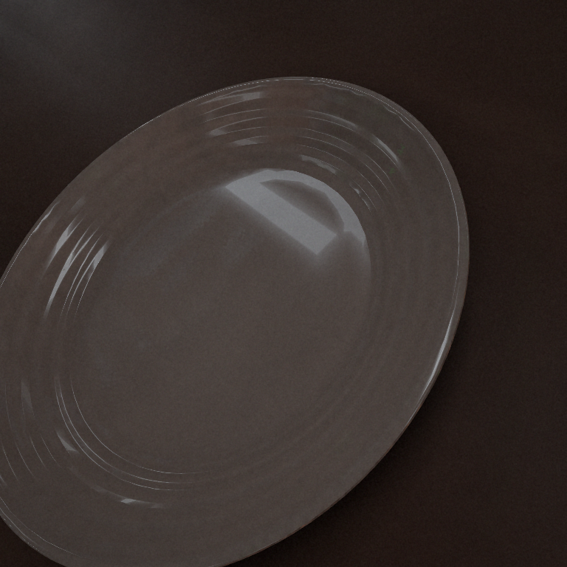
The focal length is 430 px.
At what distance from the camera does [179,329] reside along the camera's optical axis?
17.4 cm

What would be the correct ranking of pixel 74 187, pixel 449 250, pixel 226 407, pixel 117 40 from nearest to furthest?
pixel 449 250 < pixel 226 407 < pixel 74 187 < pixel 117 40

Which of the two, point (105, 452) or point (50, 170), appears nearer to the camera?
point (105, 452)

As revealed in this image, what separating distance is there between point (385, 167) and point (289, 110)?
60mm

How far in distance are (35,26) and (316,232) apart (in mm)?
479

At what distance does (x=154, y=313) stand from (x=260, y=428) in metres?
0.073

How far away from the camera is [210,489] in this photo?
0.430 ft

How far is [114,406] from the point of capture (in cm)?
16.7

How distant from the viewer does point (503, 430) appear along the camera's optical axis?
0.391 feet

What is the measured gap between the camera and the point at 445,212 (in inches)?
5.14

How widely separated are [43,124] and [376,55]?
258 millimetres

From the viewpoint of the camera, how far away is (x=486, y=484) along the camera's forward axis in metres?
0.114

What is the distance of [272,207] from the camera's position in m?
0.190

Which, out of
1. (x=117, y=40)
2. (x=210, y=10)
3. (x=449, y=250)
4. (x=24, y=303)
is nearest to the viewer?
(x=449, y=250)

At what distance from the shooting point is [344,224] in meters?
0.170

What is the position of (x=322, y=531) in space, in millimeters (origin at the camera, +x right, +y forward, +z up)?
(11, 123, -71)

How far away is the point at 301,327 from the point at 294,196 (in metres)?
0.064

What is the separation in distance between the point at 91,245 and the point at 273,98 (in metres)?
0.114

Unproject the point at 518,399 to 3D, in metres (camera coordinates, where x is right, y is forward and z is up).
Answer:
(0.067, 0.122, -0.033)

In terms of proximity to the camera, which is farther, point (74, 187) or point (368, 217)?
point (74, 187)

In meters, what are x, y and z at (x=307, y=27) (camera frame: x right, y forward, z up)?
(0.015, 0.261, 0.156)

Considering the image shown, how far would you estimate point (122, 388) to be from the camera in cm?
17.0
